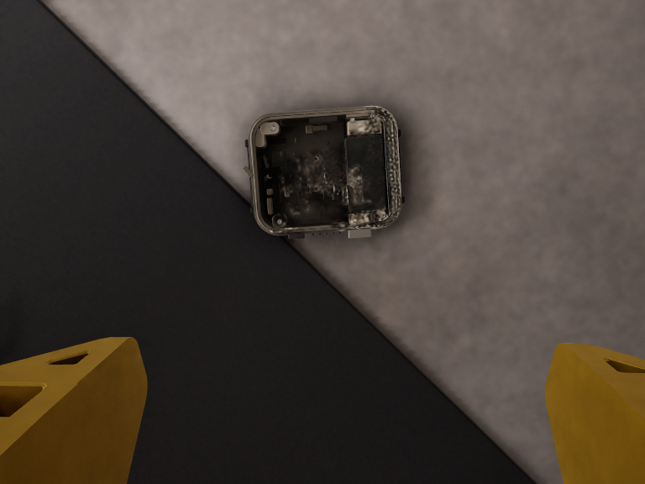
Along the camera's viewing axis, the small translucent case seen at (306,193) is 15.9 cm out.
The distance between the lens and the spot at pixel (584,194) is 16.1 cm.
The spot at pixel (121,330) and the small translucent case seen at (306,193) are 7.5 cm apart.
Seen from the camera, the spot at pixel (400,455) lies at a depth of 17.2 cm.
